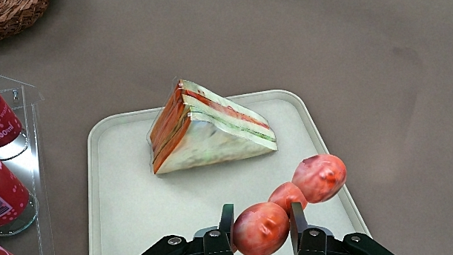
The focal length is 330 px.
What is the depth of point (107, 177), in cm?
36.7
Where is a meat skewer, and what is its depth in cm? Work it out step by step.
Pixel: (306, 184)
Opposite edges: (239, 251), (337, 157)
Size in the image = √((337 - 239)² + (251 - 157)²) = 136 px
True size ≈ 8.9 cm
Distance from the camera = focal length · true size / size in the image = 330 · 8.9 / 136 = 21.6 cm
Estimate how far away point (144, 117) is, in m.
0.415
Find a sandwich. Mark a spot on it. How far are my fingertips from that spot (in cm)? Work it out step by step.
Where the fingertips would meet: at (260, 216), depth ≈ 21.0 cm
Sandwich: at (177, 136), depth ≈ 31.4 cm
Forward = object depth - fingertip depth = 31.4 - 21.0 = 10.4 cm
Right of the fingertips ≈ -7.7 cm
Down from the fingertips ≈ -5.4 cm
Distance = √(forward² + right² + down²) = √(10.4² + (-7.7)² + (-5.4)²) = 14.0 cm
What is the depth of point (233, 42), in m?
0.531
